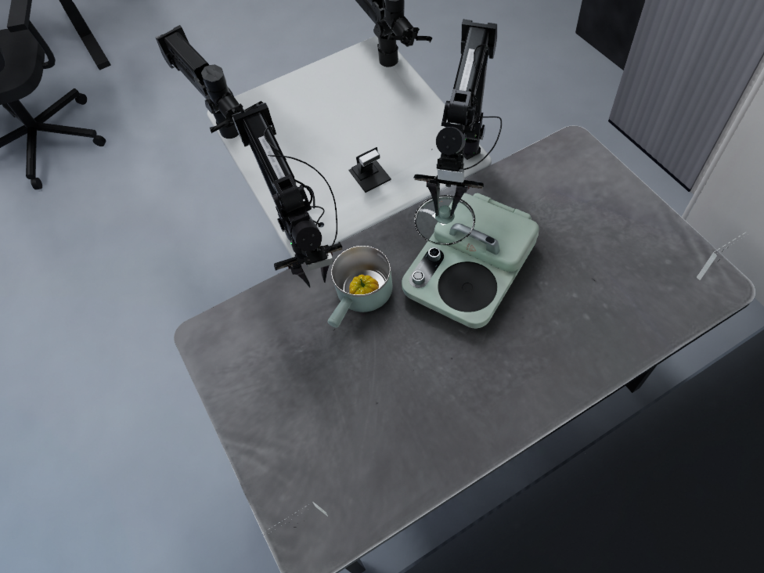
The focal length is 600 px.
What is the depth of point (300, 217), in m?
1.352
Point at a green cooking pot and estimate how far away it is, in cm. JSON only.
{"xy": [369, 263], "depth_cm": 167.8}
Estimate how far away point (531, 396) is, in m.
1.480
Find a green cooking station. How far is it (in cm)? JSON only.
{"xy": [446, 290], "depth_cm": 158.5}
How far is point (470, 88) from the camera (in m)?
1.424
